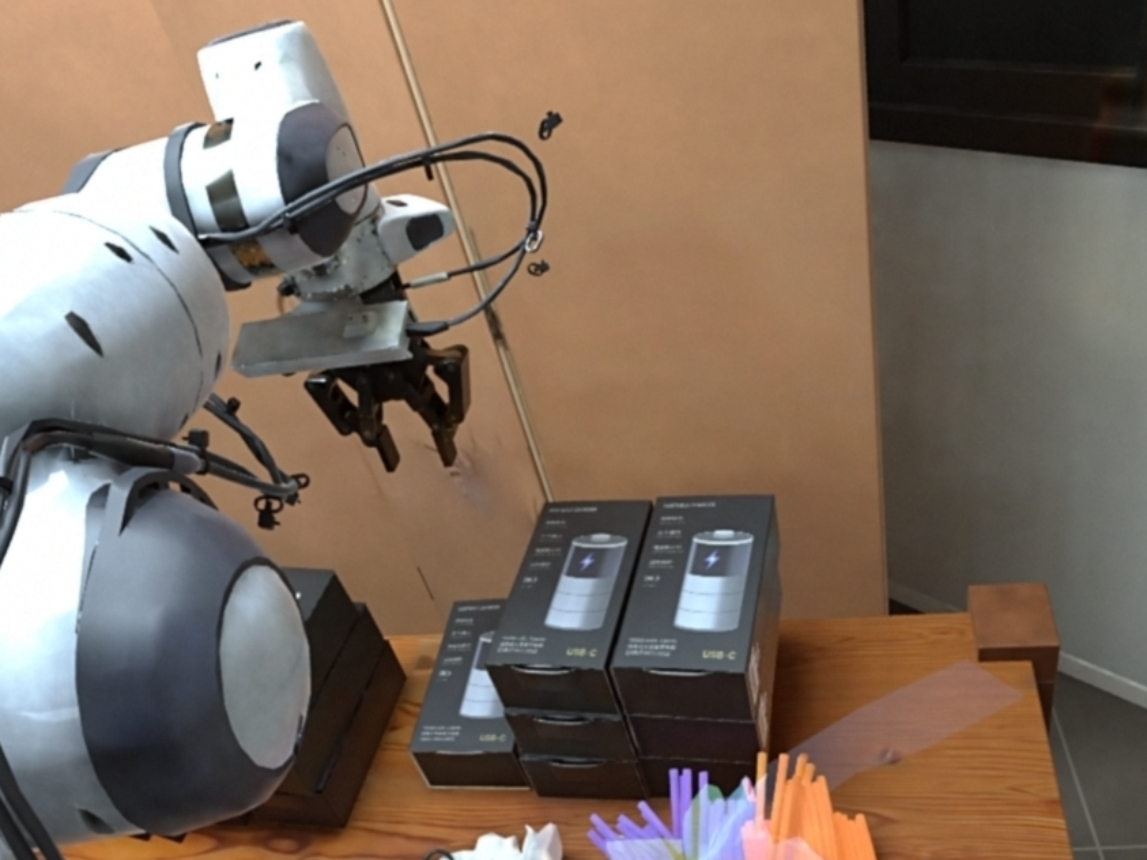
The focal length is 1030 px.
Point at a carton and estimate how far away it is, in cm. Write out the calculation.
Pixel: (563, 681)
Endpoints: (495, 684), (610, 691)
Size in the image = √((610 − 495)² + (691 − 684)²) = 115 px
True size ≈ 9.6 cm
Distance = focal length × true size / size in the image = 1030 × 9.6 / 115 = 86.0 cm
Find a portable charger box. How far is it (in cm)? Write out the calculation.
Pixel: (735, 543)
Endpoints: (631, 594), (770, 615)
Size in the image = √((770 − 631)² + (615 − 594)²) = 141 px
True size ≈ 11.3 cm
Distance = focal length × true size / size in the image = 1030 × 11.3 / 141 = 82.5 cm
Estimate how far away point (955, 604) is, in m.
1.78
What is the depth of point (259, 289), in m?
1.43
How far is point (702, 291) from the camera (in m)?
1.04
